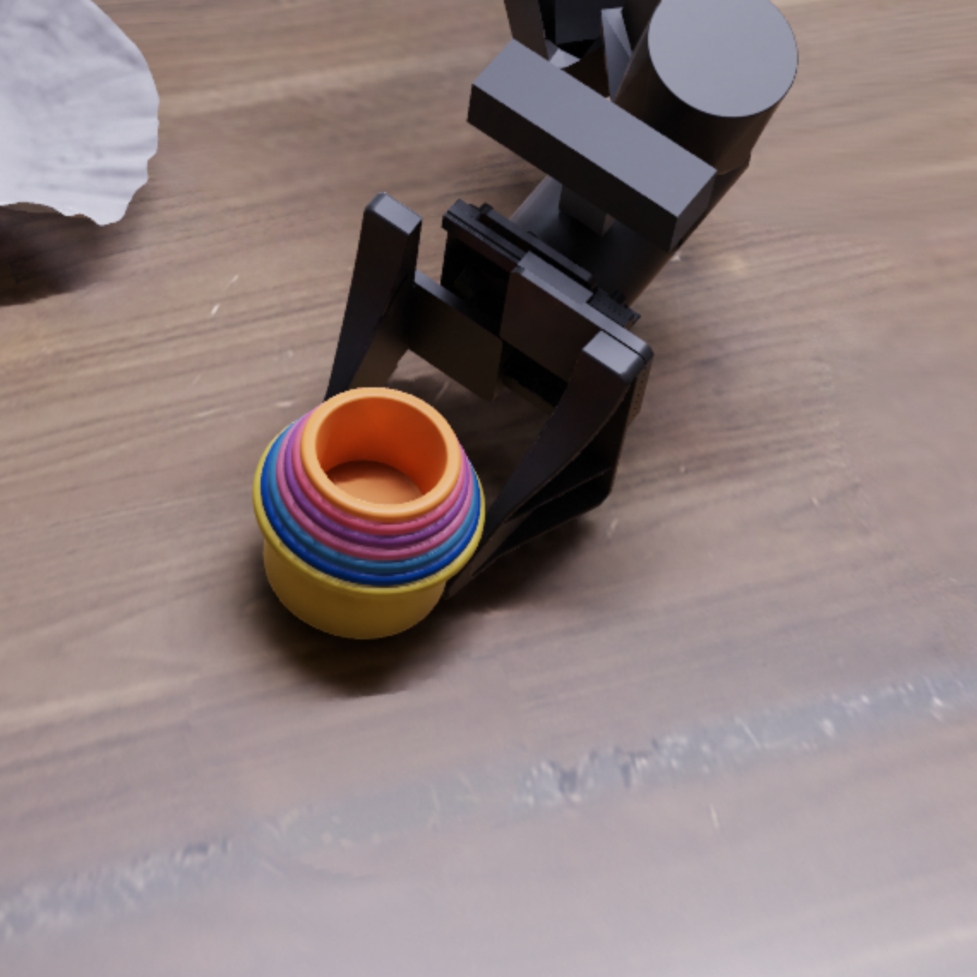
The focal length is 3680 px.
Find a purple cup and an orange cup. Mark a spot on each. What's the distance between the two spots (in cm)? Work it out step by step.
Purple cup: pixel (347, 533), depth ≈ 133.0 cm
Orange cup: pixel (360, 446), depth ≈ 137.6 cm
Difference across the image ≈ 3.3 cm
Depth difference = 137.6 - 133.0 = 4.6 cm
Distance = √(difference across the image² + depth difference²) = √(3.3² + 4.6²) = 5.7 cm
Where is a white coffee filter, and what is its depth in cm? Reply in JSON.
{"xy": [2, 52], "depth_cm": 152.3}
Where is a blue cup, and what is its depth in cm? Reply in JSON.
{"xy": [439, 563], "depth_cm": 134.5}
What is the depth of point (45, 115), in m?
1.51
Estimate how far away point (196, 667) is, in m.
1.37
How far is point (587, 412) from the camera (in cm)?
134.7
